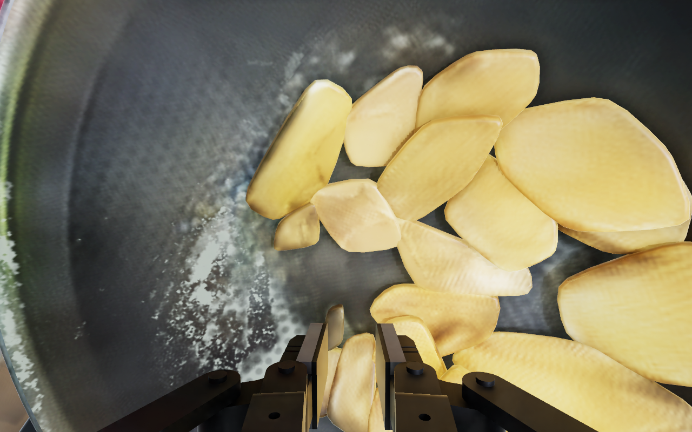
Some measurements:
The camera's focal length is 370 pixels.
Query: What's the depth to the potato slice at (435, 160)?
[A] 334 millimetres [B] 157 millimetres
Result: B
Query: does the spot at pixel (0, 290) sit further than 56 millimetres away from the lens
[A] Yes [B] No
Result: A
Query: Which is nearer to the camera, would you say: the spot at pixel (670, 323) or the spot at pixel (438, 336)?
[A] the spot at pixel (670, 323) [B] the spot at pixel (438, 336)
Result: A
Query: What's the z-distance of the spot at pixel (457, 331) from the camera?
[A] 392 millimetres [B] 184 millimetres [C] 834 millimetres [D] 1777 millimetres
Result: B
Query: Distance of the spot at pixel (407, 58) from the lens?
[A] 150 millimetres [B] 78 millimetres [C] 21 millimetres [D] 40 millimetres
Result: A
Query: Where along the depth axis is the spot at pixel (171, 147), counting from the camera?
[A] 155 millimetres [B] 74 millimetres
Result: A
Query: how about the spot at pixel (250, 152), is it farther than 300 millimetres from the camera
[A] Yes [B] No
Result: B
